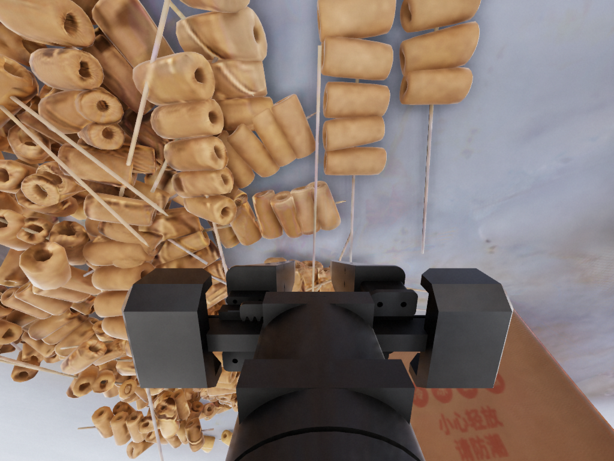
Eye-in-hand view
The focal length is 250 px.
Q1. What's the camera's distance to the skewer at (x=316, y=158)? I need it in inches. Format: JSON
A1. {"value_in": 6.8}

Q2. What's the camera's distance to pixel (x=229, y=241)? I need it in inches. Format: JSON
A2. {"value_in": 8.8}

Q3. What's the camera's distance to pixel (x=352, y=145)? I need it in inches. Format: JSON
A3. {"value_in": 6.6}

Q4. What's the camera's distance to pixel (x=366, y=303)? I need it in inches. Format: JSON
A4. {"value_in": 4.2}

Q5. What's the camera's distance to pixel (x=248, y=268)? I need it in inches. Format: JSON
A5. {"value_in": 5.5}

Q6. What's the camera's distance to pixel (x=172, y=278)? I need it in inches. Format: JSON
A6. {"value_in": 4.8}

